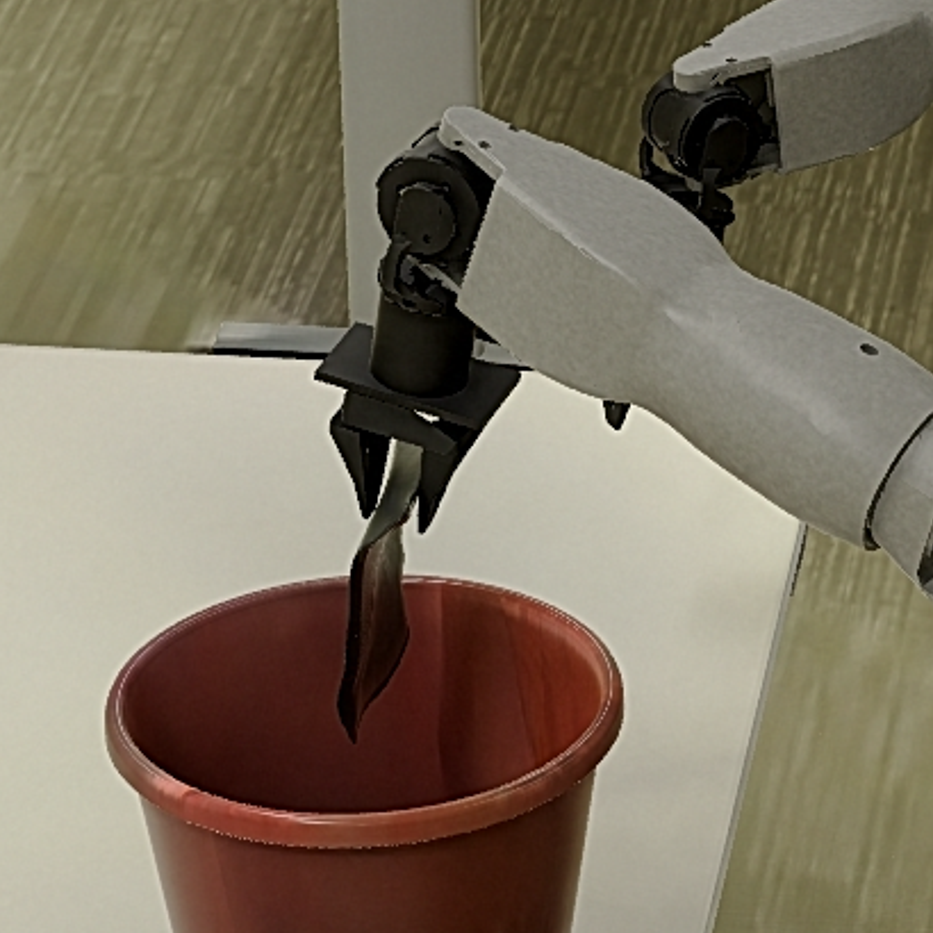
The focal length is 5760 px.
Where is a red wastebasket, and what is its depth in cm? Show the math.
Location: (460, 824)
Edge pixels: (147, 835), (573, 922)
Size in the image = √((573 - 147)² + (922 - 835)²) = 435 px
Real size ≈ 25.7 cm
Distance from the camera = focal length × real size / size in the image = 5760 × 25.7 / 435 = 340.3 cm
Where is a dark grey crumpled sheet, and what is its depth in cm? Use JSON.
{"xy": [372, 583], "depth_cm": 334.1}
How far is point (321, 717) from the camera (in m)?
3.532
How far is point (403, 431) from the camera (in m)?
3.252
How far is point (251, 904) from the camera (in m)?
3.318
